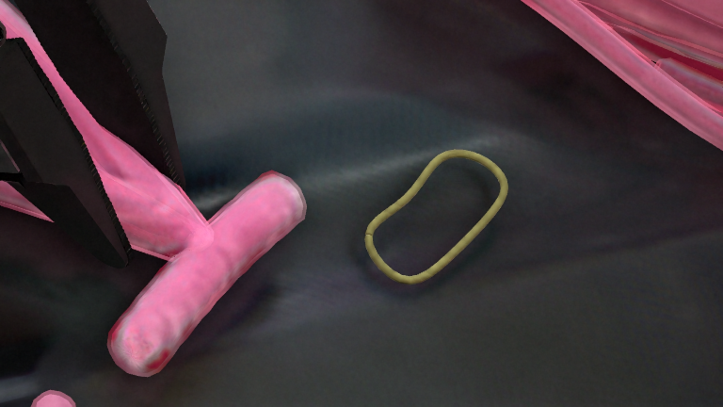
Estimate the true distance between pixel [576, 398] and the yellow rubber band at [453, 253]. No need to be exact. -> Around 0.04 m, point to point.
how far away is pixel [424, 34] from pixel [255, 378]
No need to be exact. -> approx 0.10 m
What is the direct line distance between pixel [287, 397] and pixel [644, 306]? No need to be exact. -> It comes to 0.08 m.
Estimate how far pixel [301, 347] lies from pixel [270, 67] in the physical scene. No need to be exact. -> They're about 0.07 m apart.
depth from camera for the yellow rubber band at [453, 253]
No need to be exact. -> 0.60 m.
